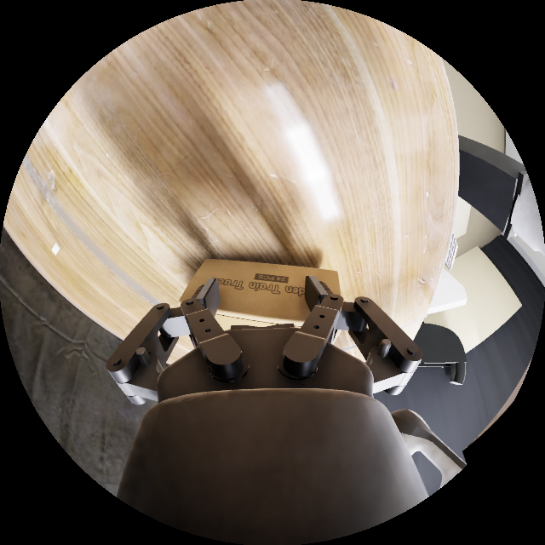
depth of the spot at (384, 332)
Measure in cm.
approx. 7.5 centimetres
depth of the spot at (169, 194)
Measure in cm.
approx. 14.7 centimetres
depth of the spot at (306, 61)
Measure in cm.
approx. 7.5 centimetres
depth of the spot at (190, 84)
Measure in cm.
approx. 8.2 centimetres
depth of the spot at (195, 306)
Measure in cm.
approx. 10.1 centimetres
